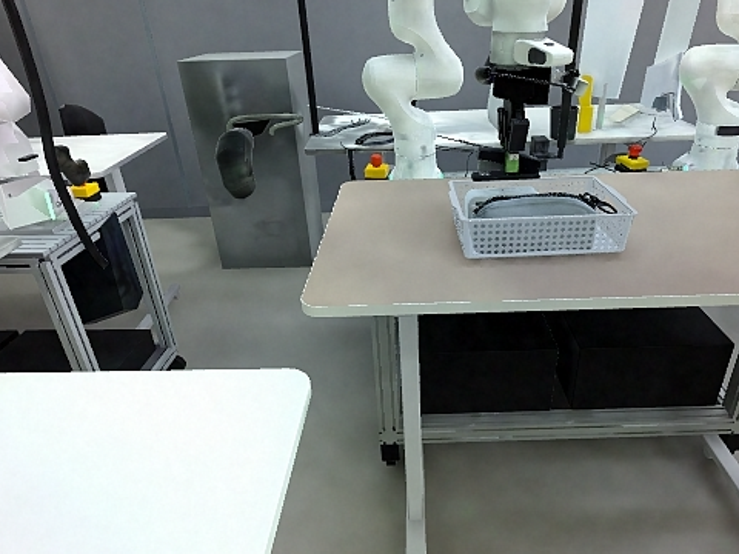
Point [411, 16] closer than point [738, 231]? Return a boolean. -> false
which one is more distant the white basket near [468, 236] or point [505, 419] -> The farther one is point [505, 419].
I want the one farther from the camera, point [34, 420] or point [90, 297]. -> I think point [90, 297].
